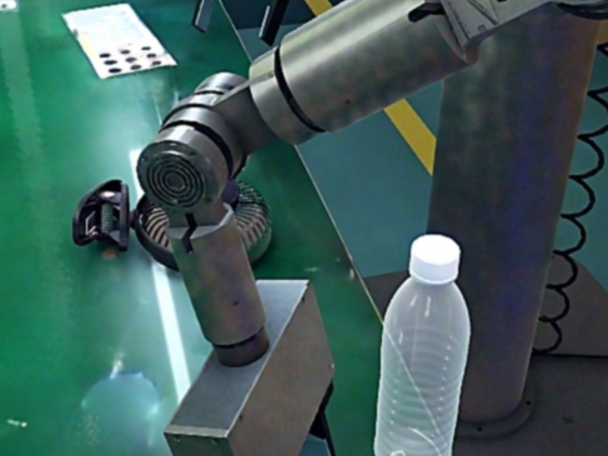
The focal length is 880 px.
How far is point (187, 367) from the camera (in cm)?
84.7
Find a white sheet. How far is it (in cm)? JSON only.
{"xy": [130, 38], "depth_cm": 148.2}
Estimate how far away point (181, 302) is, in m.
0.93
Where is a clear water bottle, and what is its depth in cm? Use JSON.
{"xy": [413, 382], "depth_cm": 66.3}
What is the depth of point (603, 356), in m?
1.28
